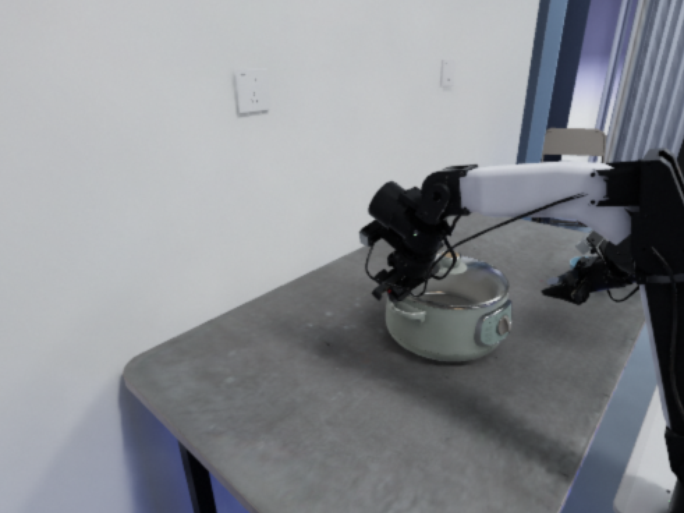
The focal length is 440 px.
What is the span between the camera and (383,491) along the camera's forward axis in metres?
0.61

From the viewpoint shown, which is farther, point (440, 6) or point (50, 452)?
point (440, 6)

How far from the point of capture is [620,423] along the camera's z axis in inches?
67.45

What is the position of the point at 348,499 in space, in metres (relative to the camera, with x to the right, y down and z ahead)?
(0.009, 0.334, 0.603)

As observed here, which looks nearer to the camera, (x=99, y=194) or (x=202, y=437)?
(x=202, y=437)

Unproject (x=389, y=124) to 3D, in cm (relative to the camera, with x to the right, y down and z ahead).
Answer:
(14.8, -41.1, 137.1)

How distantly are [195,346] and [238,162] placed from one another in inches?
16.31

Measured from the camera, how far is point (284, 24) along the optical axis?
98.2cm

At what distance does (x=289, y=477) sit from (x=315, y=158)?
30.88 inches

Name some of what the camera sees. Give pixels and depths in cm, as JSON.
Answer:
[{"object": "grey-green pot", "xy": [450, 335], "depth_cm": 82.0}]

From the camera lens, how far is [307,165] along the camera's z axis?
3.763 feet

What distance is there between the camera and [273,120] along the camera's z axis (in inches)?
40.46

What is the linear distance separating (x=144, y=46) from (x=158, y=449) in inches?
33.85

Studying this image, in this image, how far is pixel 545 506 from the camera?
1.938ft

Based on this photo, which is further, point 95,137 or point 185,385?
point 185,385

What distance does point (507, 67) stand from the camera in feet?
6.26

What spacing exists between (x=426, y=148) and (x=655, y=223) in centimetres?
119.4

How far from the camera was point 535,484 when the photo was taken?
0.62m
